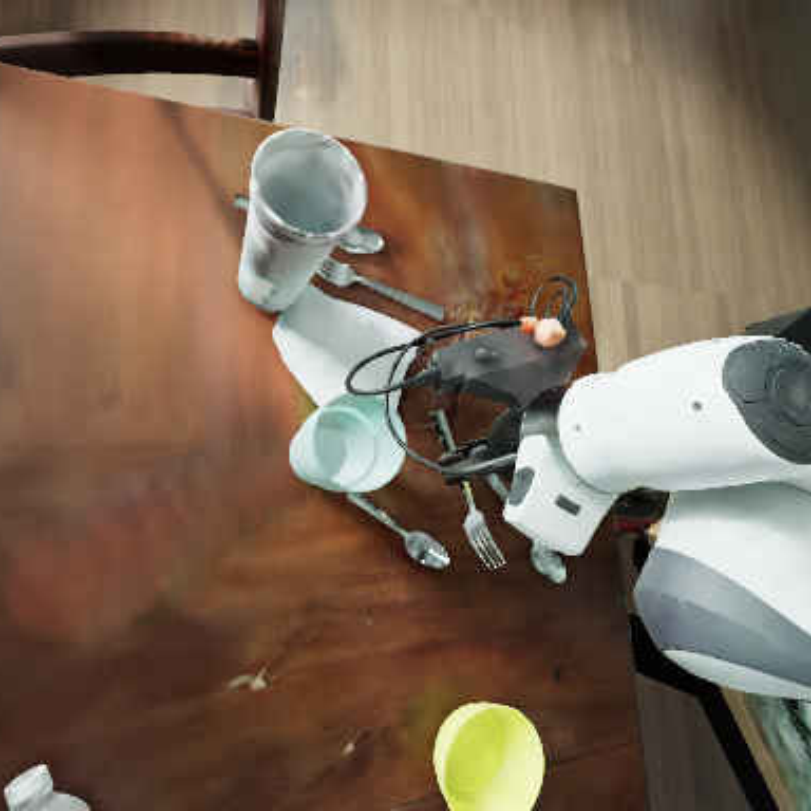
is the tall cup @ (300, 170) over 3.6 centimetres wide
Yes.
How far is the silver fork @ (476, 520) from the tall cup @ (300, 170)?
~40.3 centimetres.
